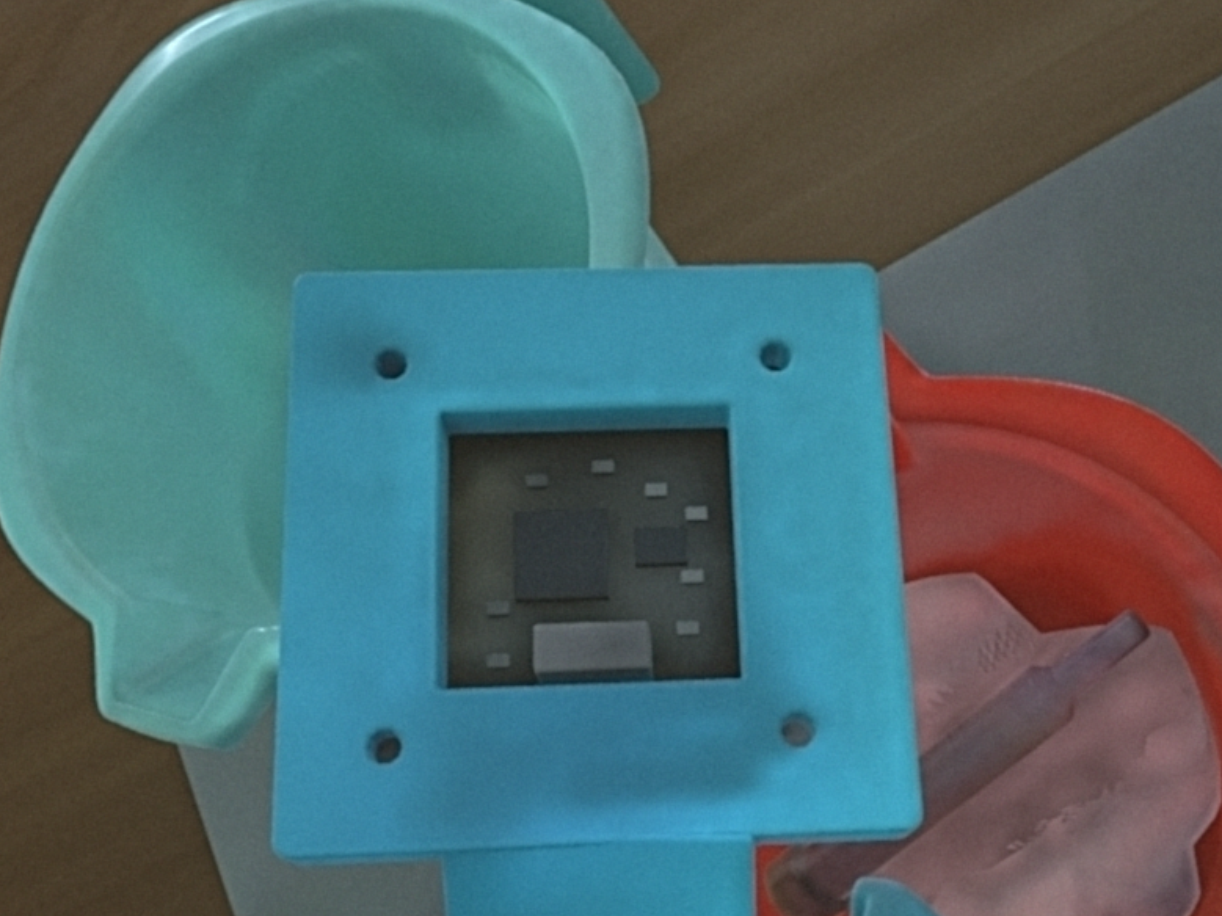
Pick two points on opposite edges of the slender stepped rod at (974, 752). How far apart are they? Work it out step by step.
Actual span: about 8.6 cm
Opposite edges: (778, 910), (1141, 619)
Span in the image = sqrt((1141 - 778)^2 + (910 - 619)^2) = 465 px
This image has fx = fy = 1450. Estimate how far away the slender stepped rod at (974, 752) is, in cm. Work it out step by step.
Depth = focal length * actual span / span in the image = 1450 * 8.6 / 465 = 26.8 cm
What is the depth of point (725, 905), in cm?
9.8
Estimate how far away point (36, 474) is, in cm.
25.3
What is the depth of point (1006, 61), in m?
0.342
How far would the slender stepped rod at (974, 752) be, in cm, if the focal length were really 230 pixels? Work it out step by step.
Depth = focal length * actual span / span in the image = 230 * 8.6 / 465 = 4.3 cm
